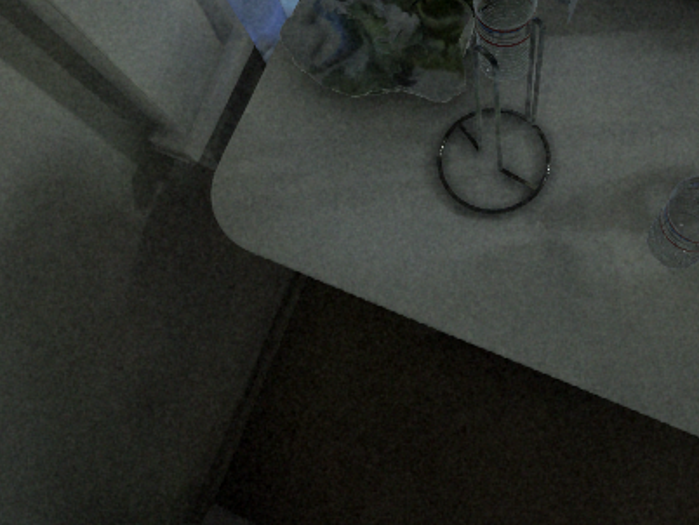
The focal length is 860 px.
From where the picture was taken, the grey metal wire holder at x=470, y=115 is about 0.95 m away.
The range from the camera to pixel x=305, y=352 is 1.70 m.
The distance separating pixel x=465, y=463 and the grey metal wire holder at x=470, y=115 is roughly 0.85 m.
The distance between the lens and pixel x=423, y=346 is 1.66 m.
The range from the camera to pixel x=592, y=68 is 0.95 m.
